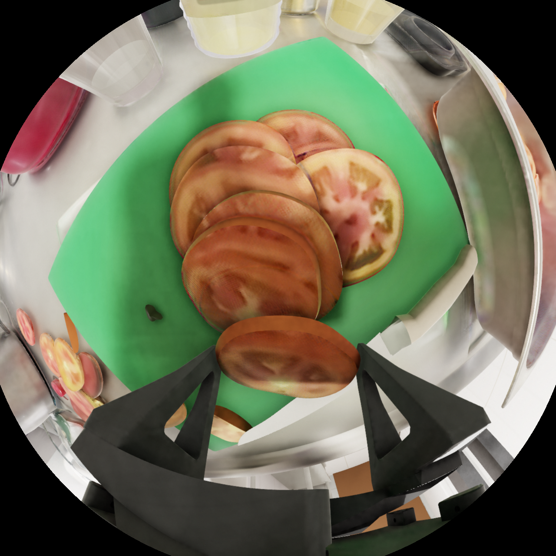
[request] The kitchen knife at column 401, row 330 within 4 centimeters of the fingers' ends?
[reply] no
